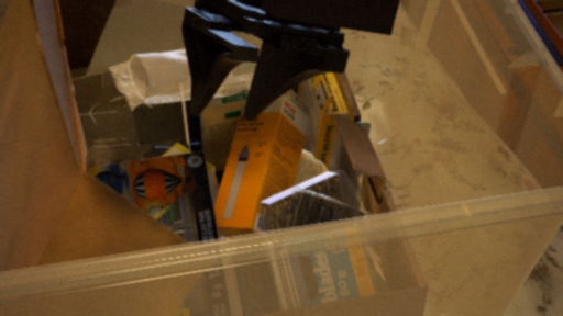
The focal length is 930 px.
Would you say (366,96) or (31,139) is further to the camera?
(366,96)

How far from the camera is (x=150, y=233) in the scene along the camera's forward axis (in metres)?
0.574

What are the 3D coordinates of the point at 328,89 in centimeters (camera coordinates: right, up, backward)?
(4.2, 6.1, -83.0)

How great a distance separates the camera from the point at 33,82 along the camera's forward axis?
26.31 inches

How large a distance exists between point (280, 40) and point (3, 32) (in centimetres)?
25.6

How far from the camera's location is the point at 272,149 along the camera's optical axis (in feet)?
2.627

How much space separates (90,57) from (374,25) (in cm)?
33.0

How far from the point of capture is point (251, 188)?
0.788 m

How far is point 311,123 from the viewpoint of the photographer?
33.47 inches

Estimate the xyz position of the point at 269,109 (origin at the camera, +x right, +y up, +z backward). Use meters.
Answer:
(-0.010, 0.043, -0.820)

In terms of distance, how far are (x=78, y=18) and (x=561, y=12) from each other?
58.6 centimetres

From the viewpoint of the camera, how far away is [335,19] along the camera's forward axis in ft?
2.030

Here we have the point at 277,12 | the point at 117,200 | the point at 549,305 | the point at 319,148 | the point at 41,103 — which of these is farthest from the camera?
the point at 319,148

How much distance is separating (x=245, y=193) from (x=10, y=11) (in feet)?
0.801

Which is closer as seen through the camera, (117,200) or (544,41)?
(117,200)

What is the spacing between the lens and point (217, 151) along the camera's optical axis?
0.874m

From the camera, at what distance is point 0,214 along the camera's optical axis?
700 millimetres

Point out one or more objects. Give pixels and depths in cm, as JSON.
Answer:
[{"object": "translucent plastic bag", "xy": [170, 80], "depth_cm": 80.0}, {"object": "razor cartridge tray", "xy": [274, 210], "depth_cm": 77.4}]
